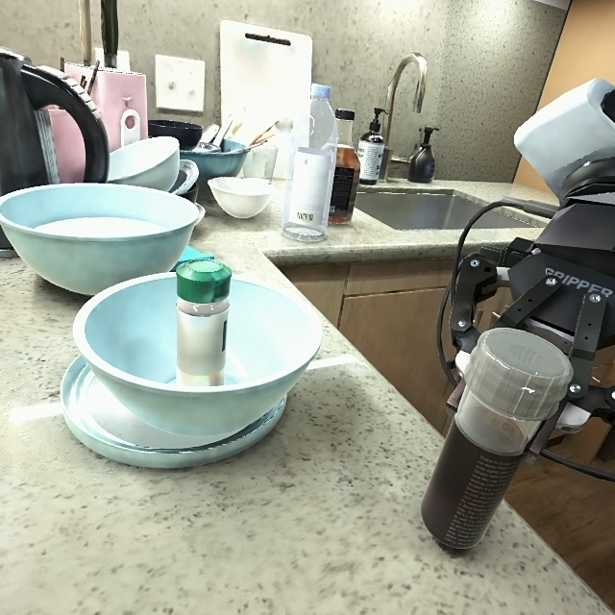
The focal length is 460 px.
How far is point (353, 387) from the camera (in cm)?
44.2
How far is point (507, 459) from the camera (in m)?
0.249
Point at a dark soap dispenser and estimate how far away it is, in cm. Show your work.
Location: (417, 170)
Edges: (419, 183), (428, 126)
Span in the image = sqrt((428 - 419)^2 + (183 - 126)^2) = 58 px
Real span: about 17.9 cm
Distance = focal length * real span / span in the image = 460 * 17.9 / 58 = 142.0 cm
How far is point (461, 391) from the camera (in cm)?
27.2
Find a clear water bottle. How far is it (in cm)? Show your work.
Location: (318, 154)
Edges: (303, 240), (318, 97)
Span in the image = sqrt((318 - 303)^2 + (240 - 97)^2) = 144 px
Real span: about 23.4 cm
Distance = focal length * real span / span in the image = 460 * 23.4 / 144 = 74.8 cm
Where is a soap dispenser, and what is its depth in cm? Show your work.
Location: (369, 171)
Edges: (358, 144), (383, 148)
Span in the image = sqrt((383 - 358)^2 + (148 - 144)^2) = 25 px
Real span: about 7.3 cm
Distance = focal length * real span / span in the image = 460 * 7.3 / 25 = 134.3 cm
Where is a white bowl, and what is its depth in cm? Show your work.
Location: (225, 192)
Edges: (213, 194), (267, 201)
Span in the image = sqrt((267 - 213)^2 + (201 - 194)^2) = 54 px
Real span: about 10.3 cm
Distance = focal length * real span / span in the image = 460 * 10.3 / 54 = 87.7 cm
